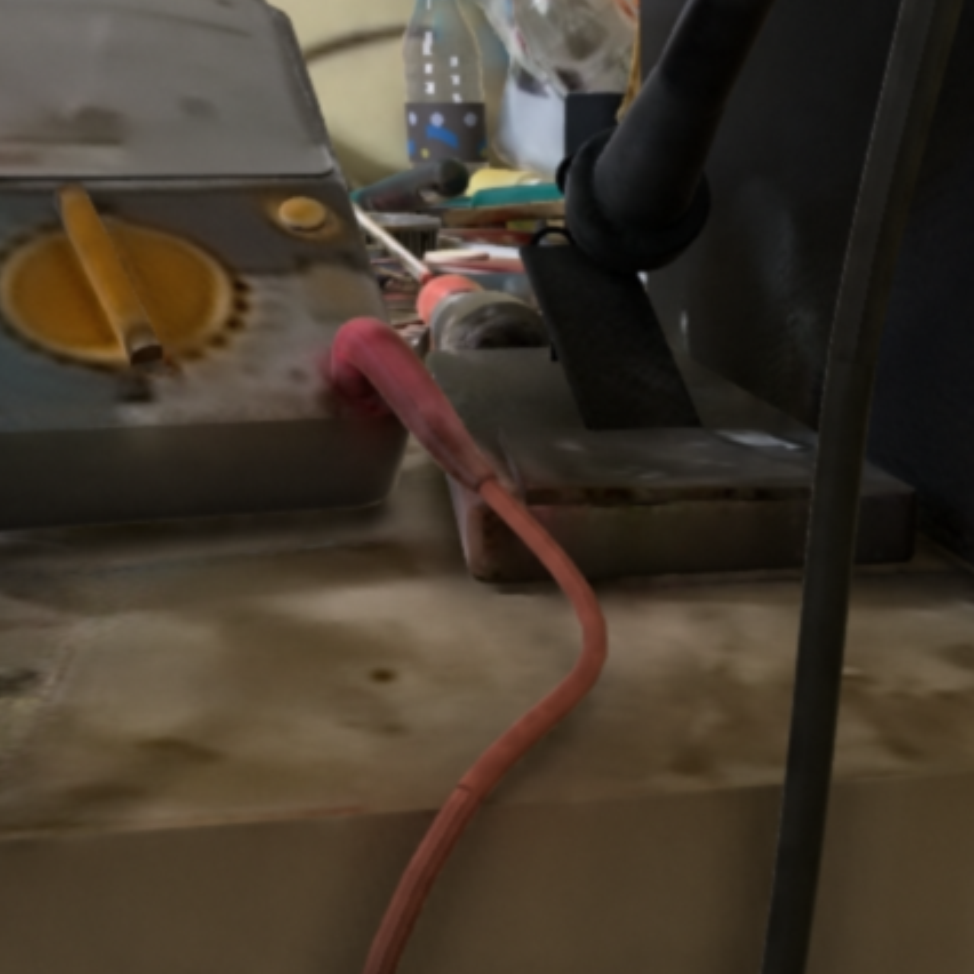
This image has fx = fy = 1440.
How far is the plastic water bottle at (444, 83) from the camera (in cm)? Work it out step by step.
Actual size ≈ 4.9 cm
Opposite edges: (405, 87), (482, 81)
Apparent size = √((482 − 405)² + (87 − 81)²) = 77 px
Depth = focal length × actual size / apparent size = 1440 × 4.9 / 77 = 91.6 cm
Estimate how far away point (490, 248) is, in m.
0.712
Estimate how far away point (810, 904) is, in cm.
16.0
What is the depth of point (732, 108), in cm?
34.6
